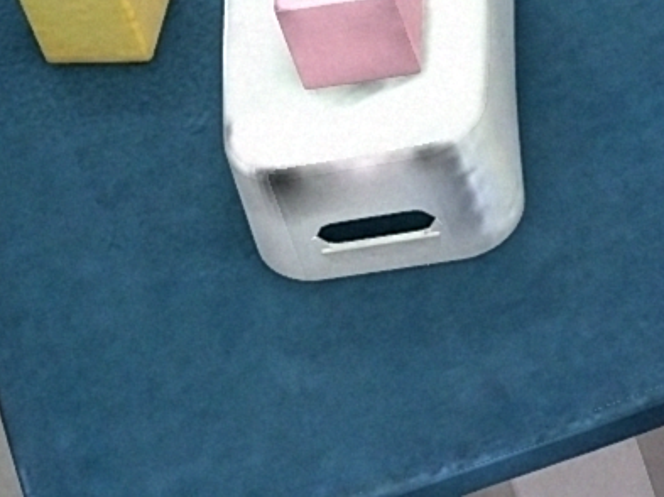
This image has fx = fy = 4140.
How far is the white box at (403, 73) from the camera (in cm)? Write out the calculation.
Real size ≈ 17.3 cm
Edge pixels: (223, 84), (514, 67)
Size in pixels = √((514 − 223)² + (84 − 67)²) = 291 px
Depth = focal length × real size / size in pixels = 4140 × 17.3 / 291 = 246.1 cm
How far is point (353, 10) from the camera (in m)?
2.321
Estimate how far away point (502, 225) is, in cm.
237.8
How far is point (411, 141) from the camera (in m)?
2.327
